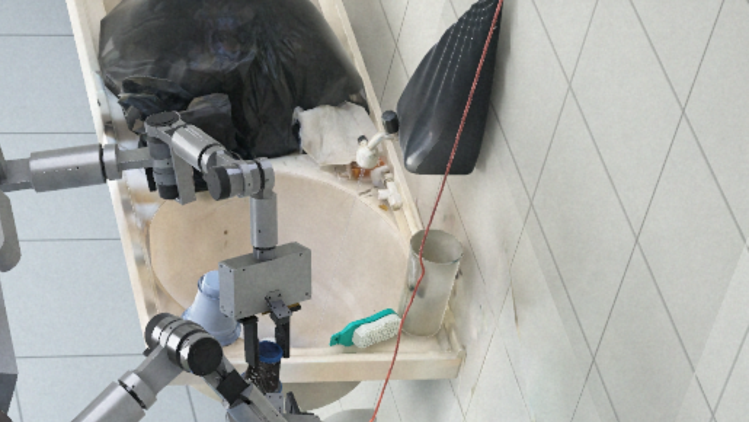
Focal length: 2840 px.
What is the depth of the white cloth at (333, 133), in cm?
515.7
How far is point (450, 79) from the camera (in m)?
4.587
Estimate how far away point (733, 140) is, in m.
3.751
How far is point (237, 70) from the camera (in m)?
5.018
